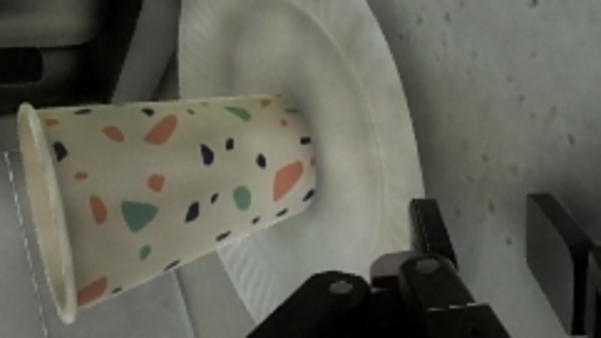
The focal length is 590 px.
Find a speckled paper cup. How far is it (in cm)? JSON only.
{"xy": [120, 219], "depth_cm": 21.6}
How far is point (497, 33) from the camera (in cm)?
17.7
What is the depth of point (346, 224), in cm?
26.1
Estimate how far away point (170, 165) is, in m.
0.230
